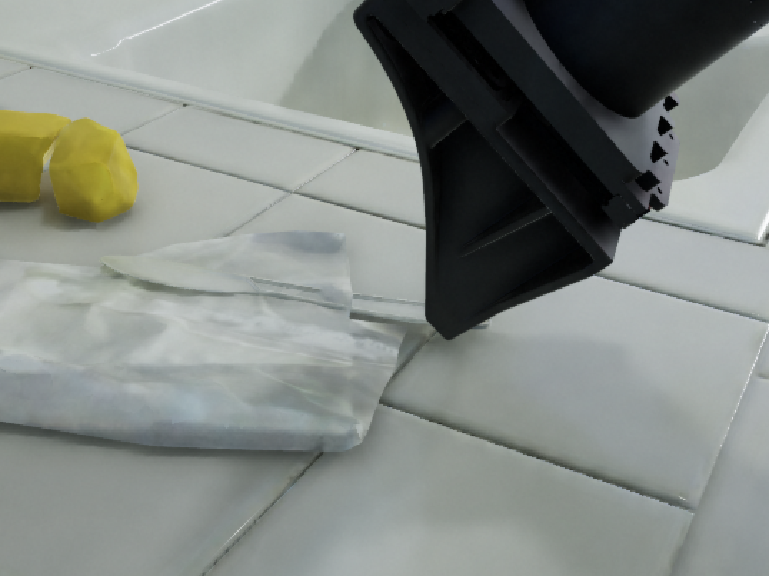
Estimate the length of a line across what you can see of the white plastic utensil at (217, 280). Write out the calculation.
Physical size ≈ 8.7 cm
Edges: (101, 264), (318, 295)
Size in pixels = √((318 - 101)² + (295 - 264)²) = 219 px
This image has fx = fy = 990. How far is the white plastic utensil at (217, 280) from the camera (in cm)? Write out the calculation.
Depth = focal length × physical size / size in pixels = 990 × 8.7 / 219 = 39.3 cm
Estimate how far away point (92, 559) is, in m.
0.264
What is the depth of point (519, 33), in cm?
25.8
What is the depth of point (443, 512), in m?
0.286
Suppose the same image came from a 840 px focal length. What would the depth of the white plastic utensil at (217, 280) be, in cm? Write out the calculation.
Depth = focal length × physical size / size in pixels = 840 × 8.7 / 219 = 33.4 cm
